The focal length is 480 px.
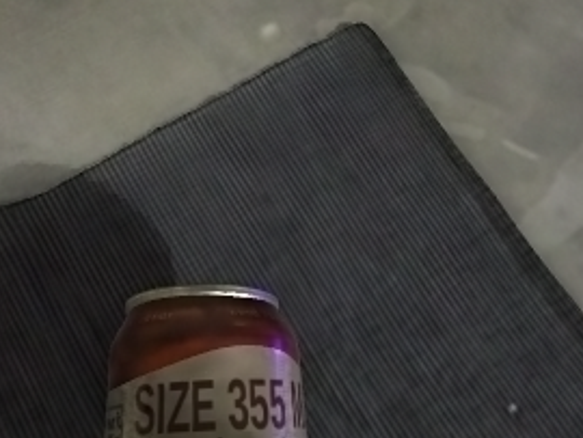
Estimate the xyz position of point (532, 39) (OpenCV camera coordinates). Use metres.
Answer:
(0.126, -0.101, 0.299)

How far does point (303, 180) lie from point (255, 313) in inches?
4.26

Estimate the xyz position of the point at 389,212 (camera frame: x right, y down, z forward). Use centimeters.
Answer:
(4.2, -0.4, 25.4)

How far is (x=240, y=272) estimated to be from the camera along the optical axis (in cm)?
22.9

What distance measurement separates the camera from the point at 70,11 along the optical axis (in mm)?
234

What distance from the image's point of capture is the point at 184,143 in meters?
0.234

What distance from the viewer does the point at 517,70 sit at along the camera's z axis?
29.3 centimetres

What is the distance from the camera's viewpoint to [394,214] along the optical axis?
255mm

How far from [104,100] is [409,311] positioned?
181 millimetres

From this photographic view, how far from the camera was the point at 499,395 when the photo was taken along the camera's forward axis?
0.250 meters

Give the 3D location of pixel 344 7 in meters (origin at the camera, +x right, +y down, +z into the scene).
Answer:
(0.024, -0.119, 0.275)

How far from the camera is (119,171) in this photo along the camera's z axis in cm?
22.3

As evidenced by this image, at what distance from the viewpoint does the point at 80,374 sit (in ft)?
0.658

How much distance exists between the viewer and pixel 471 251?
0.261 meters
